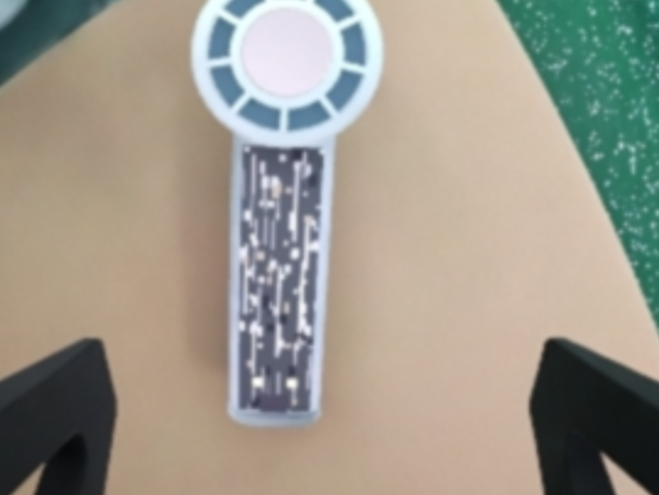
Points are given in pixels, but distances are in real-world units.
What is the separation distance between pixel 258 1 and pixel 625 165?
0.608 ft

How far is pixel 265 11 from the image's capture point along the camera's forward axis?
0.15 meters

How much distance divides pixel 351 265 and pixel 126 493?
0.448ft

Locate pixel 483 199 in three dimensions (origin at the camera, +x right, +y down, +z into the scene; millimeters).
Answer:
(60, -19, 232)

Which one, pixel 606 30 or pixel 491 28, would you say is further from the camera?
pixel 606 30

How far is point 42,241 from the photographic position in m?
0.23

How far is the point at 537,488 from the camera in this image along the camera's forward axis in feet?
0.81

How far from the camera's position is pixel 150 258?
0.23 meters

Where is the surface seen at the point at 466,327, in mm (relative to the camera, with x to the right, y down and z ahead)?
(54, 31, 237)

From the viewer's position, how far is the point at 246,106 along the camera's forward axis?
0.537ft

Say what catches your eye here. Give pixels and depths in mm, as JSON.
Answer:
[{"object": "white handheld fan", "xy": [300, 50], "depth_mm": 157}]

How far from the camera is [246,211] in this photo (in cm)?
18.6

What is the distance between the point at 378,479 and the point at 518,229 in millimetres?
116

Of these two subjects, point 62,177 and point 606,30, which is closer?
point 62,177

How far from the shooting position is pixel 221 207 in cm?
22.8

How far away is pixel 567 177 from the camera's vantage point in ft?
0.76

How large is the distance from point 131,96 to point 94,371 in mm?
165
